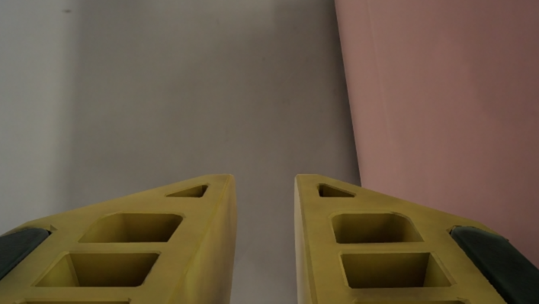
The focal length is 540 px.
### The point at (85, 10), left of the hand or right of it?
left

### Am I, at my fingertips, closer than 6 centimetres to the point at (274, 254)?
No.

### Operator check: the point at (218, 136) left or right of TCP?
left

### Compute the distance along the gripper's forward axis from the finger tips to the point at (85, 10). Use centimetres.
13.9

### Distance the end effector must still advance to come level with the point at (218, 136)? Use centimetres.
9.6

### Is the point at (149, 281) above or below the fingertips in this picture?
Below.

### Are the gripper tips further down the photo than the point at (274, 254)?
No.

